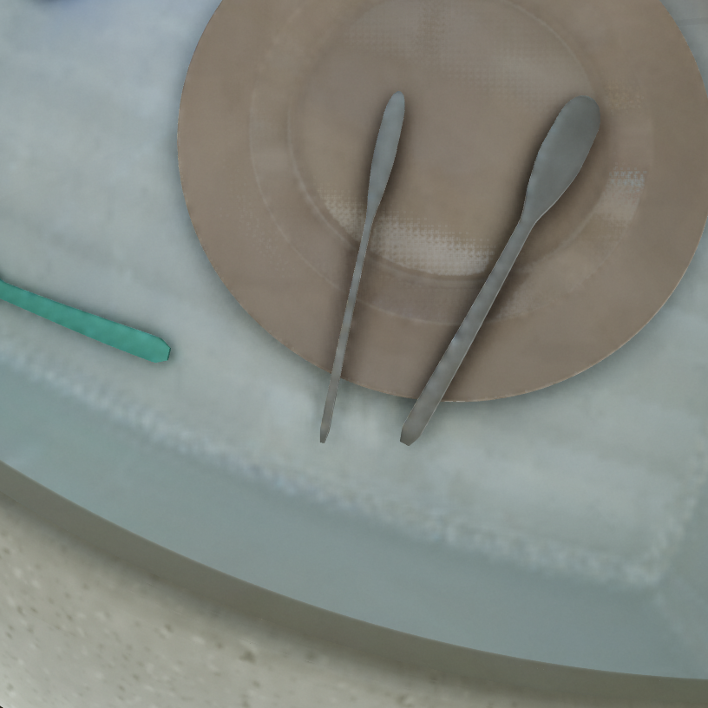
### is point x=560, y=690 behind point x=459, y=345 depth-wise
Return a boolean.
false

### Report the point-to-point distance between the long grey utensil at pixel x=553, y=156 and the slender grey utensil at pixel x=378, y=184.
My estimate is 3.3 inches.

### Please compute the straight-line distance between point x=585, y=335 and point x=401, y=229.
Close to 3.8 inches.

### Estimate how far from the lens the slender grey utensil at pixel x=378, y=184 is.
Maybe 9.5 inches.

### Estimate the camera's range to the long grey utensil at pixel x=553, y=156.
It's about 9.4 inches away.

